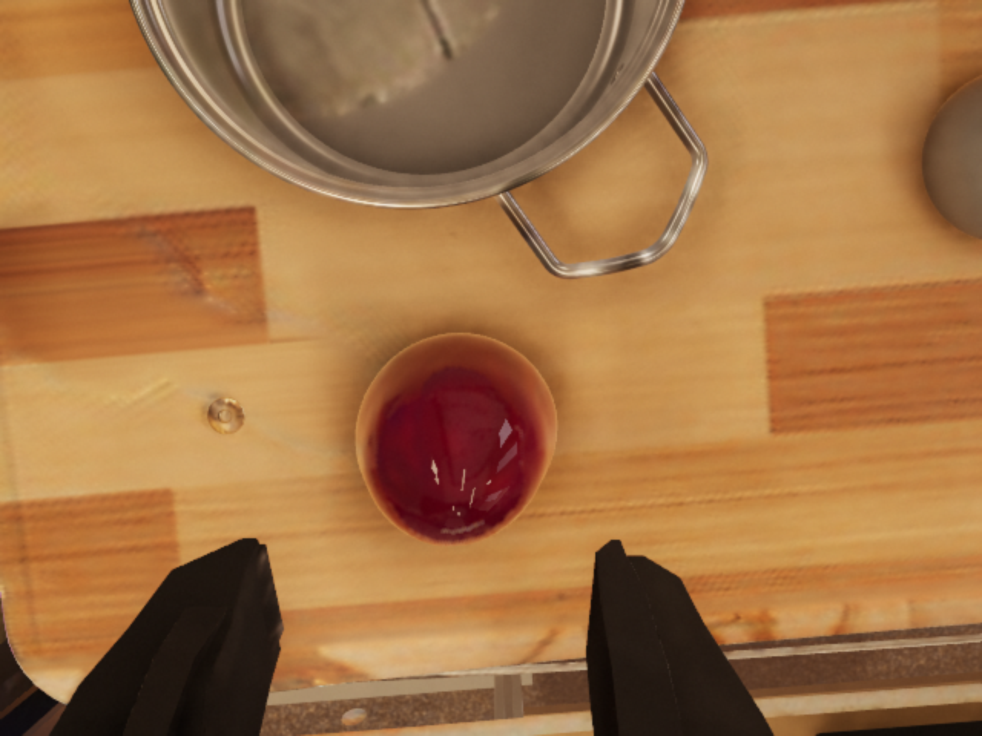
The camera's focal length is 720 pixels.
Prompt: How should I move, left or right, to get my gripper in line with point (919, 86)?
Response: Right.

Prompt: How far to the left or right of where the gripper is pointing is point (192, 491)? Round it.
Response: 2 inches left.

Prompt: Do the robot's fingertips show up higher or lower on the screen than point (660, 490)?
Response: Lower.

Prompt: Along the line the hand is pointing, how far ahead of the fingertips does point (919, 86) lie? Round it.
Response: 3 inches.

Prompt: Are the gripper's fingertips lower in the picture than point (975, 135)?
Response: Yes.

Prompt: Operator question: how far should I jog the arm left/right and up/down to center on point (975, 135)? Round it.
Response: 4 inches right / 2 inches up.

